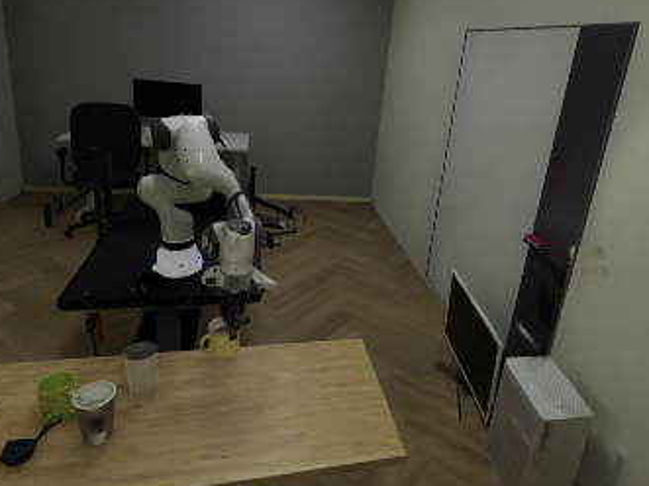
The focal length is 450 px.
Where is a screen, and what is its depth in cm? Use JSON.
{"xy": [481, 340], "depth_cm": 218.4}
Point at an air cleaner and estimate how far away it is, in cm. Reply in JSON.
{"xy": [538, 465], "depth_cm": 168.2}
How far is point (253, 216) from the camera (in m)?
1.335
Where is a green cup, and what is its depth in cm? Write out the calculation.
Pixel: (59, 387)
Opposite edges: (55, 372), (55, 420)
Size in the image = 420 - 372 = 48 px
Real size ≈ 12.0 cm
Depth = focal length * real size / size in the image = 450 * 12.0 / 48 = 112.5 cm
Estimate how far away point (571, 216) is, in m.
1.966
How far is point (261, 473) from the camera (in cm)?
109.4
